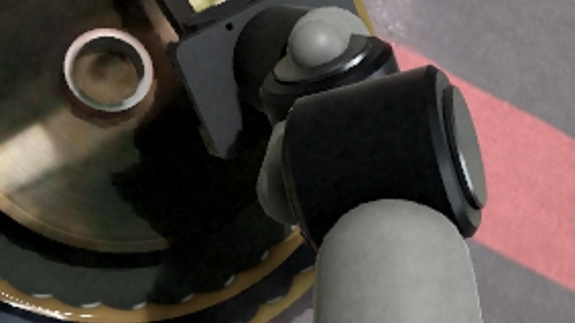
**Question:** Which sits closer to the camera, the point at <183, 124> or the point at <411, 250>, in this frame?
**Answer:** the point at <411, 250>

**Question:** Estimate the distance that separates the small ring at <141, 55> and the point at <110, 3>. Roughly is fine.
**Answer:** 4 cm

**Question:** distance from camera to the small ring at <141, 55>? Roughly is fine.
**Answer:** 63 cm

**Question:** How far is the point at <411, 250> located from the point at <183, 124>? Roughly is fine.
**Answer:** 35 cm

